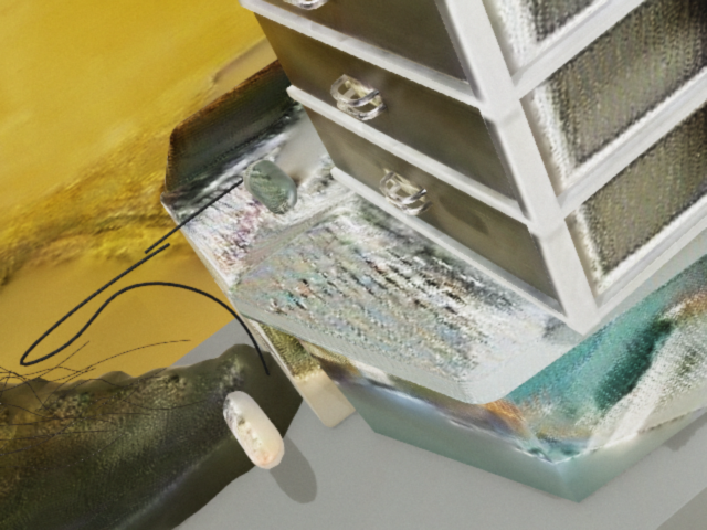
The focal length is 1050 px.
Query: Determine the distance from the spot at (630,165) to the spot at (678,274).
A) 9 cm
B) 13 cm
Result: B
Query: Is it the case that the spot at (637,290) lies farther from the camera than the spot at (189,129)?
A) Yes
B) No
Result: B
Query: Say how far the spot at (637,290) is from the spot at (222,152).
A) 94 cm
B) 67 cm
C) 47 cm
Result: C
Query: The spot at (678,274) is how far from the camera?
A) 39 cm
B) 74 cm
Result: B
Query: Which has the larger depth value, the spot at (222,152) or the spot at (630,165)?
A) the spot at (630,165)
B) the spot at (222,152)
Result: B
